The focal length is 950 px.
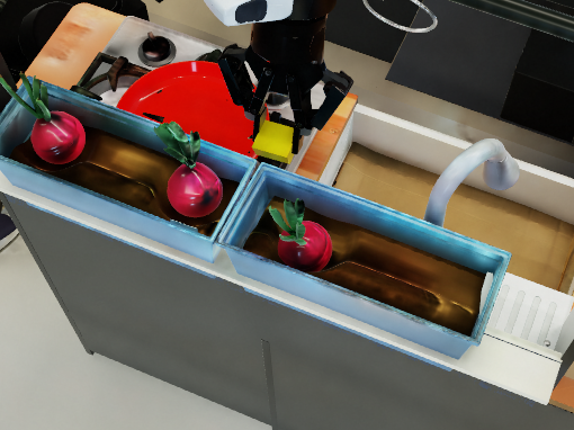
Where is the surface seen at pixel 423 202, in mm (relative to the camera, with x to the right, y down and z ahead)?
(176, -17, 1217)

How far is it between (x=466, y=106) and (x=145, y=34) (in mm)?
834

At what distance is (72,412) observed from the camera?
158.5cm

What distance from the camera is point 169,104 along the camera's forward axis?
1.151m

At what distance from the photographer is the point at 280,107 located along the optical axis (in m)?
1.169

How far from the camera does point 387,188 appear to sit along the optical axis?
1229mm

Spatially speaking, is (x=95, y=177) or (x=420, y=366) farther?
(x=420, y=366)

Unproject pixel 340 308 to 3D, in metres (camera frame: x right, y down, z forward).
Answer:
(0.053, 0.093, 0.934)

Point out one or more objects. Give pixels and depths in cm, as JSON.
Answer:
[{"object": "blue planter box", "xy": [378, 247], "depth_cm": 93.1}, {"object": "gray faucet", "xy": [499, 160], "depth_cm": 92.7}, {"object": "yellow block", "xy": [279, 148], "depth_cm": 102.2}, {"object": "radish", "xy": [304, 248], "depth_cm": 90.6}]

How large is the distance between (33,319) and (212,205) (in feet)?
2.719

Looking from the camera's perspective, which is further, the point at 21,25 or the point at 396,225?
the point at 21,25

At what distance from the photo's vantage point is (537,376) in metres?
0.907

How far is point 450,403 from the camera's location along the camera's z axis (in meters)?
1.122

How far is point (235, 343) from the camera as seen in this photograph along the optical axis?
1266 millimetres

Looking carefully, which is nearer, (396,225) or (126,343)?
(396,225)

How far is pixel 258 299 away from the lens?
1104 mm

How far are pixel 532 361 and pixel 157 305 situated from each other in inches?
21.44

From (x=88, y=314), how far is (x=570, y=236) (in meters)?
0.710
